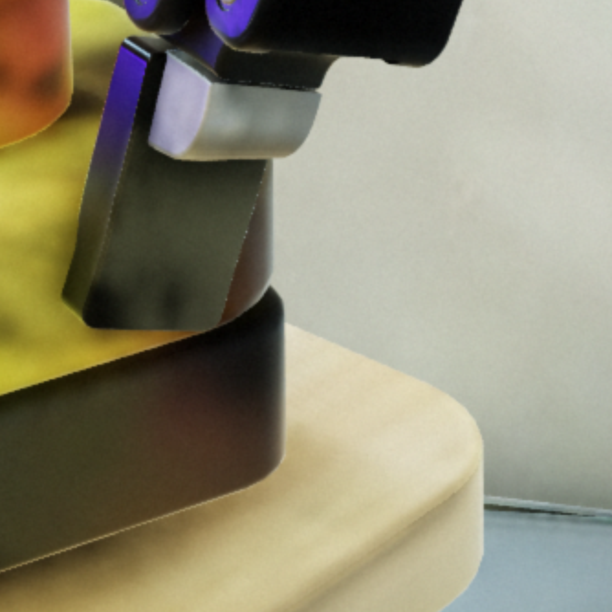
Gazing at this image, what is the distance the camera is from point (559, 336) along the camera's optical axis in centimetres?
116.0

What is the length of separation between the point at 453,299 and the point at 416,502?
80.7cm

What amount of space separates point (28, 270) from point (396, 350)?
0.883m

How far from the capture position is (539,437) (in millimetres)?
1191

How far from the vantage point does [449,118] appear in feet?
3.695

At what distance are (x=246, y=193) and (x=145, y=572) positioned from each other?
63mm

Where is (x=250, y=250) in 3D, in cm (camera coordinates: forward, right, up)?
(33.6, -0.7, 0.7)

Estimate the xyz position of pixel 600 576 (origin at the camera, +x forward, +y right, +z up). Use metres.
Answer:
(1.103, 0.128, -0.118)

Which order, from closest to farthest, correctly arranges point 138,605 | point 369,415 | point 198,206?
point 198,206 < point 138,605 < point 369,415

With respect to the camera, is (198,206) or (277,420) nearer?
(198,206)

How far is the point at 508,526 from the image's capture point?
1147 mm

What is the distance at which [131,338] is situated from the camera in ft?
1.088

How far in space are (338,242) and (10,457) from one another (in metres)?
0.853

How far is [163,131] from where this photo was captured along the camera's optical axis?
30.9cm

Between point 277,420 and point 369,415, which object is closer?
point 277,420

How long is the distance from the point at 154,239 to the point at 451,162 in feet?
2.705

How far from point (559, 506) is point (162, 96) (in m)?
0.869

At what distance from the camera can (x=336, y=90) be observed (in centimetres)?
114.2

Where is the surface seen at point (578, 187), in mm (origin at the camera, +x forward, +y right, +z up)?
(1119, 121, 52)

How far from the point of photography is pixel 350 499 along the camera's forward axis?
36.9 centimetres

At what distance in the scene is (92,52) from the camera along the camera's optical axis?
14.13 inches

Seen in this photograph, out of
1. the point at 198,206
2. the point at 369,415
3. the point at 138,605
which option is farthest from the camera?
the point at 369,415

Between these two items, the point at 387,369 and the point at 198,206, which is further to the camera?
the point at 387,369
